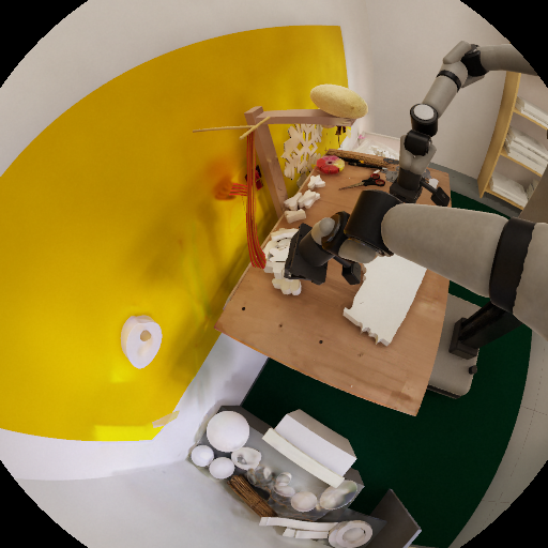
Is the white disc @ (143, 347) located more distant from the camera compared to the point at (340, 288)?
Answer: no
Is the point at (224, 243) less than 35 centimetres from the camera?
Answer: no
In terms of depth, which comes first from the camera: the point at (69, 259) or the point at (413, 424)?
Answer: the point at (69, 259)
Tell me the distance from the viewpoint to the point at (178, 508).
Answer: 41.4 centimetres
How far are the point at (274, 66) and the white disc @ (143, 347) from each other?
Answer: 79.7 centimetres
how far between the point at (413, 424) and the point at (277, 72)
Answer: 153.6 centimetres
